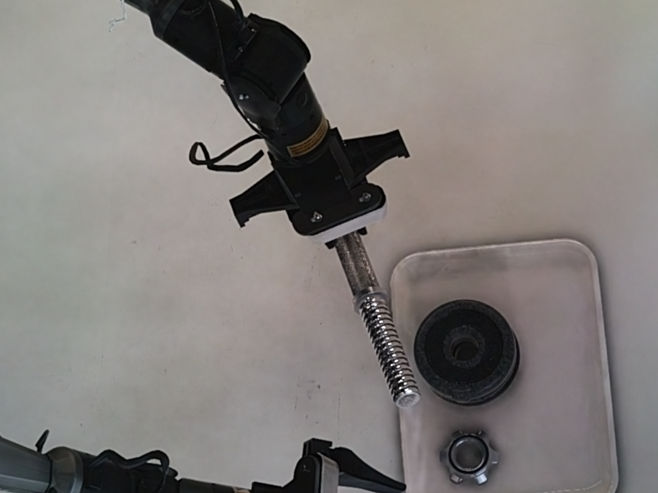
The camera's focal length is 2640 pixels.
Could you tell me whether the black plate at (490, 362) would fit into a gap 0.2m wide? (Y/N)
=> Y
